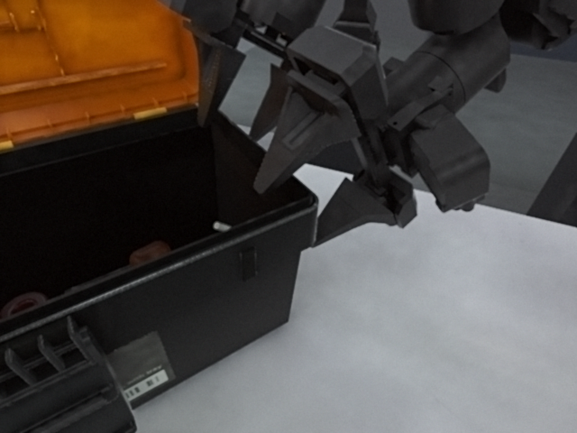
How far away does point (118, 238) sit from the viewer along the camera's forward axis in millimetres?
356

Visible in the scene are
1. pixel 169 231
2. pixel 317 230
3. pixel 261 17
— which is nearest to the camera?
pixel 261 17

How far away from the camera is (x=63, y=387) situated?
7.28 inches

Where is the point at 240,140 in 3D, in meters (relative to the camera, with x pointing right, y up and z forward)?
(-0.041, 0.065, 0.306)

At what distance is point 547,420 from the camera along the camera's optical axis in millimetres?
279

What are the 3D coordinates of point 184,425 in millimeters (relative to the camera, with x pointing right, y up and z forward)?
(-79, -158, 270)

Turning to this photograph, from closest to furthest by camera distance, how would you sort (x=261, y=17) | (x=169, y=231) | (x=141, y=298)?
1. (x=141, y=298)
2. (x=261, y=17)
3. (x=169, y=231)

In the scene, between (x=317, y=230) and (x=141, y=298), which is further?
(x=317, y=230)

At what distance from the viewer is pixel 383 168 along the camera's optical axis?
29.6 cm

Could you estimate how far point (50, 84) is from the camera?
294mm

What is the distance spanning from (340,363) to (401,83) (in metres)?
0.231

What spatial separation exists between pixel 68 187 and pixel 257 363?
22.1 cm

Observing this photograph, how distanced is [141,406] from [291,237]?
183mm

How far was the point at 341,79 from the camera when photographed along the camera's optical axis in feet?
0.621

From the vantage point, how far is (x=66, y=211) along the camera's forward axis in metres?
0.314

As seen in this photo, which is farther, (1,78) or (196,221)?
(196,221)

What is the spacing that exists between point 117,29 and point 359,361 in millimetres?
354

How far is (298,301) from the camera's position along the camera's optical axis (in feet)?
1.169

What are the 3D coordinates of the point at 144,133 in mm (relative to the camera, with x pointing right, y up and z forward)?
(-128, 74, 317)

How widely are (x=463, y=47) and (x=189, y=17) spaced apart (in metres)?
0.185

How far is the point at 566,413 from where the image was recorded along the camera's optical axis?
28.3 centimetres

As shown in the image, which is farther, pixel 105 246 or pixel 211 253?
pixel 105 246

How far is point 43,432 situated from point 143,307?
0.249ft
